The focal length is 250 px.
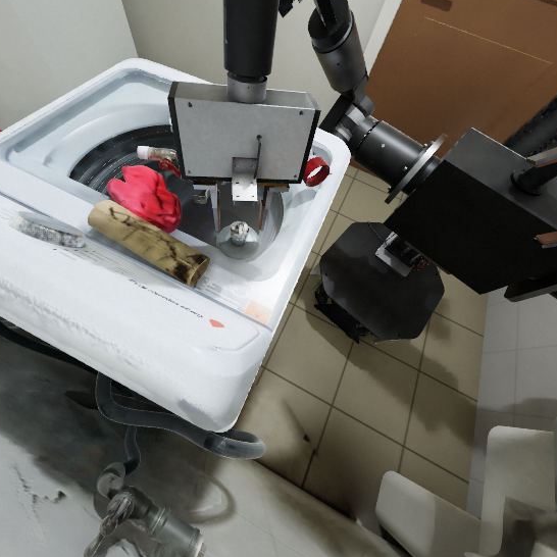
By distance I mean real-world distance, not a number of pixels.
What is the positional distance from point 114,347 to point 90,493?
0.319m

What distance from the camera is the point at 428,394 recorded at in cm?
134.3

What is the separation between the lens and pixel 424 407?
1.316m

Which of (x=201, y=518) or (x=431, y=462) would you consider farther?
(x=431, y=462)

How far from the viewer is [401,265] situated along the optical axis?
1.204 meters

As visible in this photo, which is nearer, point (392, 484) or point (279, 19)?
point (392, 484)

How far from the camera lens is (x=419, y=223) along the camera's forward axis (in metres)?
0.707

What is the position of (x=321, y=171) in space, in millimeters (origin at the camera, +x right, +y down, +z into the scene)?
(83, -213, 488)

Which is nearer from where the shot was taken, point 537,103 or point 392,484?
point 392,484

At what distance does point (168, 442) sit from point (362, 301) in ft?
2.845

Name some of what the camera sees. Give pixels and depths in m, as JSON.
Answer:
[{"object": "metal valve tap", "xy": [160, 155], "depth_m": 0.429}, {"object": "red cloth", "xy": [151, 190], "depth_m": 0.396}, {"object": "washing machine", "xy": [43, 288], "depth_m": 0.211}]

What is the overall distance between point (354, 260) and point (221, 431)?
1.008 metres

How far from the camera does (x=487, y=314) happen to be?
61.67 inches

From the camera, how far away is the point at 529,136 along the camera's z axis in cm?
65.9

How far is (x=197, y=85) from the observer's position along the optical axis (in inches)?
8.98

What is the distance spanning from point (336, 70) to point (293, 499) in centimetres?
125.6

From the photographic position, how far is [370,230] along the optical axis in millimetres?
1272

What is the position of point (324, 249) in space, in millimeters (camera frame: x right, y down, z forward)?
(278, -189, 1556)
